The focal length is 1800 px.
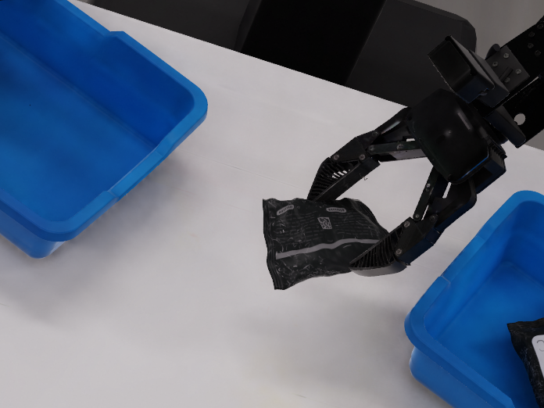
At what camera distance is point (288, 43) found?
235.8 cm

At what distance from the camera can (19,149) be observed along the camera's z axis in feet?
5.39

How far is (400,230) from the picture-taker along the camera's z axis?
60.35 inches

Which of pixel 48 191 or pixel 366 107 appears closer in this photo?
pixel 48 191

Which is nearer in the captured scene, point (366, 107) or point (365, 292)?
point (365, 292)

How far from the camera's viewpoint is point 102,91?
1.70 metres

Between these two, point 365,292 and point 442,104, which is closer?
point 442,104

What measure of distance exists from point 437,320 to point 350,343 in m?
0.08

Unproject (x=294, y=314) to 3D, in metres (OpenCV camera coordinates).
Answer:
(0.020, 0.100, 1.620)

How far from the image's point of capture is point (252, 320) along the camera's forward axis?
1.60 m

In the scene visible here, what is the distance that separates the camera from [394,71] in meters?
2.59

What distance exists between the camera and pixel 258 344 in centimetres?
158.7

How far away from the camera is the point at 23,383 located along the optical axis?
149.1 centimetres

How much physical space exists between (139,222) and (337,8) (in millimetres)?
746

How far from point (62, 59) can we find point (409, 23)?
1.05 m

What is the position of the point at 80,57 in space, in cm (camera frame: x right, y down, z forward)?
(-18.0, -13.8, 169.0)

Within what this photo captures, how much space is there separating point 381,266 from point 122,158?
29.1cm
